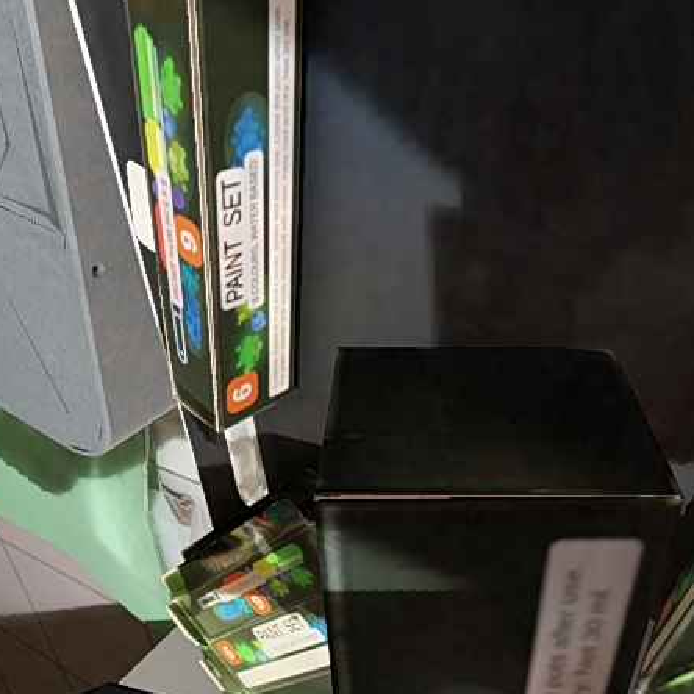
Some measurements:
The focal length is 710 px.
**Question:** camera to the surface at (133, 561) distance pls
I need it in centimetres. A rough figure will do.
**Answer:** About 104 centimetres.

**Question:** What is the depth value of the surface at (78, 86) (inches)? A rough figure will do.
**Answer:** About 15 inches.

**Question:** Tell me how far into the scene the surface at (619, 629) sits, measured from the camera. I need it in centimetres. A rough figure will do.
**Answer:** About 9 centimetres.

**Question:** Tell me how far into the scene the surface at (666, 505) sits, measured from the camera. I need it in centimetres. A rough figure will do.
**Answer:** About 8 centimetres.

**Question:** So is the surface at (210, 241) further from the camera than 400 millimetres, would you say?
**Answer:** No.

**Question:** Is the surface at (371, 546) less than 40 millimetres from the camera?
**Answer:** No.

